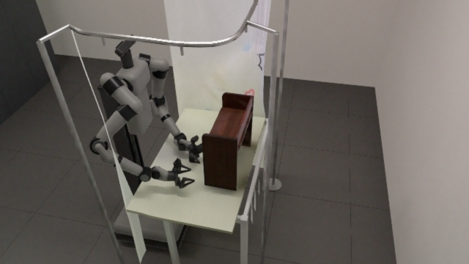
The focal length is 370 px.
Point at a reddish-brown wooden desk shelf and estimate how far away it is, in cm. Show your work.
Position in the image: (237, 109)
Edges: (220, 187), (232, 93)
Apparent size = √((232 - 220)² + (187 - 93)²) = 95 px
Real size ≈ 54.4 cm
Depth = focal length × real size / apparent size = 370 × 54.4 / 95 = 211.9 cm
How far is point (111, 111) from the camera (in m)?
2.116
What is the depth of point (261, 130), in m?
2.472
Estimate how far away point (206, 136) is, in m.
1.852
